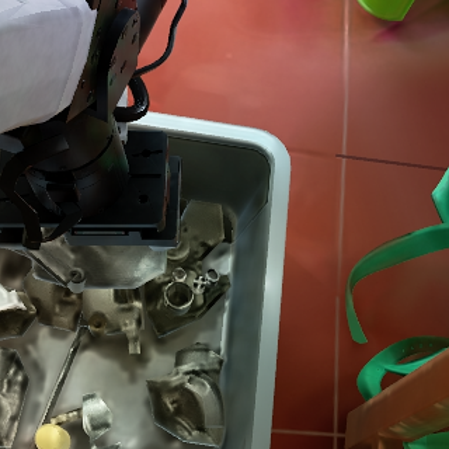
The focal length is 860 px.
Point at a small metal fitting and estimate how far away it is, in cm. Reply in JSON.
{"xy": [94, 418], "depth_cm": 76.8}
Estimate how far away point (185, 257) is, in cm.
82.3
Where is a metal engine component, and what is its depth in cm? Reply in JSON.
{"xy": [192, 409], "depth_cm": 77.1}
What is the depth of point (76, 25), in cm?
31.9
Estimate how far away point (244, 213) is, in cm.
85.8
